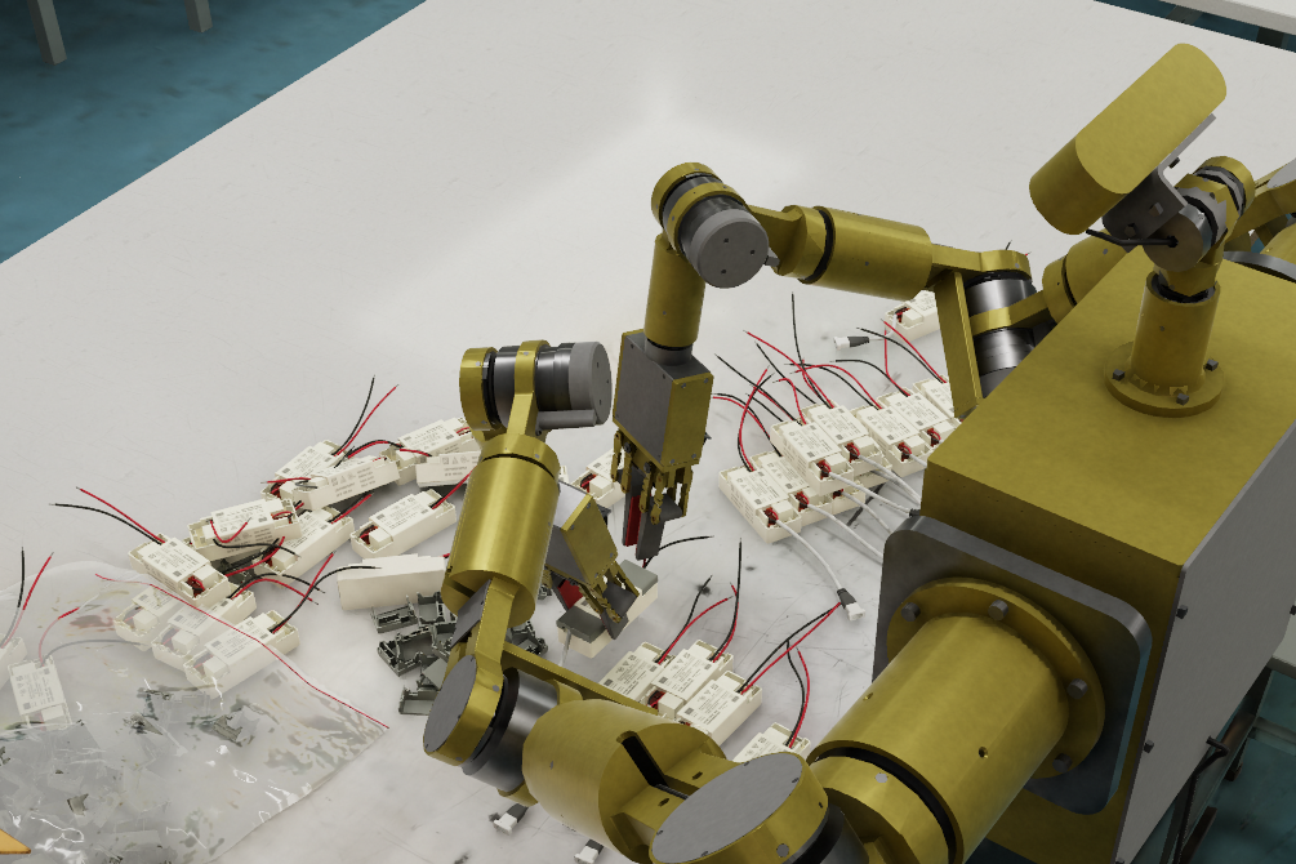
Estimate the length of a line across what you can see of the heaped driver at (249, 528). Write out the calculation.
Physical span: about 10.8 cm
Opposite edges: (188, 531), (300, 527)
Apparent span = sqrt((300 - 188)^2 + (531 - 527)^2) = 112 px
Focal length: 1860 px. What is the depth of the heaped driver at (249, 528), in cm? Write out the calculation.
Distance = focal length * physical span / apparent span = 1860 * 10.8 / 112 = 179.4 cm
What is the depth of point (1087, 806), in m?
1.111
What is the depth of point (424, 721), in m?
1.697
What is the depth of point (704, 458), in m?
1.970
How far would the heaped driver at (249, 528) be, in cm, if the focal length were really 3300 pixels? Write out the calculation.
Distance = focal length * physical span / apparent span = 3300 * 10.8 / 112 = 318.2 cm
